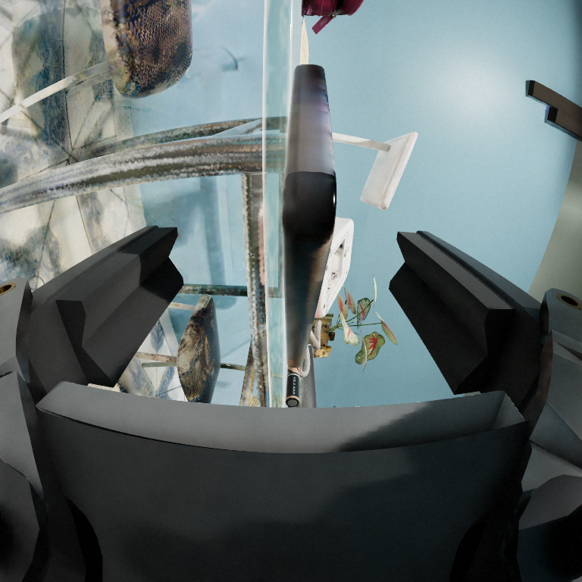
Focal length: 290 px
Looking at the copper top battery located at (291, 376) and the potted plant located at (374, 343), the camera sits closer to the copper top battery.
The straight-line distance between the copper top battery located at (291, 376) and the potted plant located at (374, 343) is 64.3 cm.
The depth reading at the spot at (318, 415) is 2.5 cm.
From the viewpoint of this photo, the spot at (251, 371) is 81.2 cm away.
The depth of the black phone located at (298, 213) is 5.5 cm.
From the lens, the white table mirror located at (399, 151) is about 49.1 cm away.
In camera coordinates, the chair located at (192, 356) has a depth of 87.9 cm.
